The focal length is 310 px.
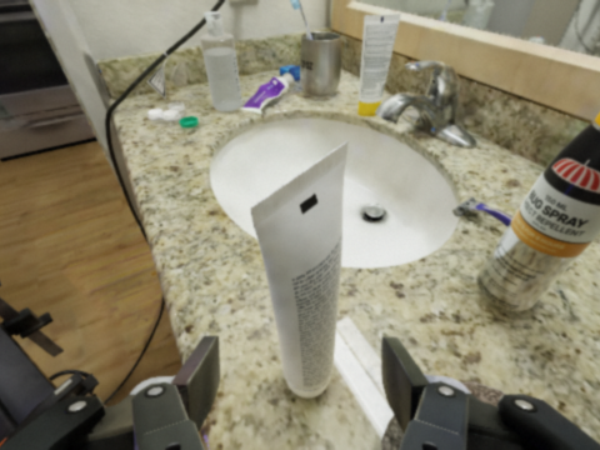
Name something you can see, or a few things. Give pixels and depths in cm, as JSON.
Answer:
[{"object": "white tube", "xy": [295, 288], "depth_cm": 14.0}, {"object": "insect repellent spray can", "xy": [556, 216], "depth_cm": 22.2}, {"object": "faucet", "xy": [443, 118], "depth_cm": 52.0}, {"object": "translucent bottle", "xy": [226, 99], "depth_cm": 60.1}, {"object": "metal cup", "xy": [316, 51], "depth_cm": 60.1}]

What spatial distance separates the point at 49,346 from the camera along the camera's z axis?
0.556 m

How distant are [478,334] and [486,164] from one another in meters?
0.304

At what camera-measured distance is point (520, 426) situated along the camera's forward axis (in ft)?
0.257

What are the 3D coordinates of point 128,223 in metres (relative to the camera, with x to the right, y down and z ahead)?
(-0.895, -0.009, 1.629)

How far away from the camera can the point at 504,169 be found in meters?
0.466

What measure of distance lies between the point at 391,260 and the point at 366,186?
0.742ft

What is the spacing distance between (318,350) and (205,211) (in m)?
0.268

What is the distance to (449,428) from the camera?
7.6 centimetres

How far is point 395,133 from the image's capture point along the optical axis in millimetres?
567

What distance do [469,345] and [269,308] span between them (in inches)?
7.07

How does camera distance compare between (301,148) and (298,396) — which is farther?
(301,148)

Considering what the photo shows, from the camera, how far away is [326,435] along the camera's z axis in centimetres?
22.2

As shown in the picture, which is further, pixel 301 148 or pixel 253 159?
pixel 301 148

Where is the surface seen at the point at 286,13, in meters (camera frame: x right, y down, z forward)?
(-0.032, -0.510, 0.752)

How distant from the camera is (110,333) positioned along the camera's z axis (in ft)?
3.879

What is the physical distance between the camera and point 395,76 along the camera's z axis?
66.1 centimetres

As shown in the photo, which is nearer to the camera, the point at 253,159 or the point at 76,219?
the point at 253,159
